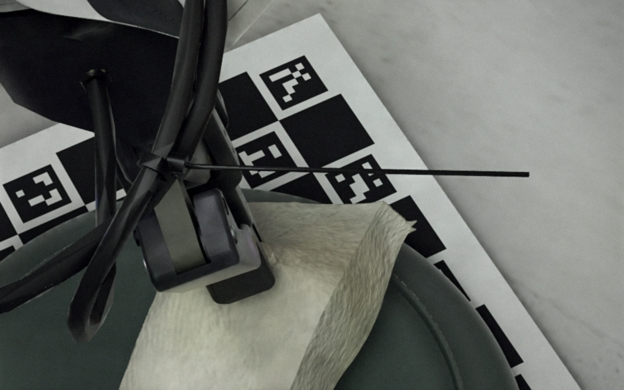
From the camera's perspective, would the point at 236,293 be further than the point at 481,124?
No

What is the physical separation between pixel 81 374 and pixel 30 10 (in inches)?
9.91

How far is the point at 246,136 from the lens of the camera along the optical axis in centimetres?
86.2

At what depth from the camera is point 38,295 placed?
45.4 centimetres

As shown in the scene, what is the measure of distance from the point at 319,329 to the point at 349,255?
32 mm

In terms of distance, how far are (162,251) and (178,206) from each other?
1.4 centimetres

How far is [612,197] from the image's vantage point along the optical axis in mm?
884

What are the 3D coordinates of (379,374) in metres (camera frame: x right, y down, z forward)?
(0.025, 0.067, 0.756)

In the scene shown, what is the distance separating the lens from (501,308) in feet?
2.662

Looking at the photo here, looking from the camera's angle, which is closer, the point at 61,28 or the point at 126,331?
the point at 61,28

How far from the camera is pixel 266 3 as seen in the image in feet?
1.622

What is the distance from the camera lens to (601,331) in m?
0.843

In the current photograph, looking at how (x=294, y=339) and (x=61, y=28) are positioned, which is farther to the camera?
(x=294, y=339)

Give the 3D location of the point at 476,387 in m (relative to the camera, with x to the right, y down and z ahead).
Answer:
(0.061, 0.071, 0.756)

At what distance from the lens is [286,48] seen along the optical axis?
2.915 feet

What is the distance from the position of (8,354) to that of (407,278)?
15.4 centimetres

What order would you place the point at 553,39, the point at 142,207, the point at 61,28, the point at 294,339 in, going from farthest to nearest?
the point at 553,39, the point at 294,339, the point at 61,28, the point at 142,207

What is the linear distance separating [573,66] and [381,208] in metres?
0.238

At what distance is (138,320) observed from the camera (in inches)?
30.38

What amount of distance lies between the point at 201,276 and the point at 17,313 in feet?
0.687

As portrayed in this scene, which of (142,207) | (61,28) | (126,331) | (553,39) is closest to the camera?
(142,207)

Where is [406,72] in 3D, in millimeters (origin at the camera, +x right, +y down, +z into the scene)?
(43, -55, 921)

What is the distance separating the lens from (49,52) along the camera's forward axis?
0.544 m
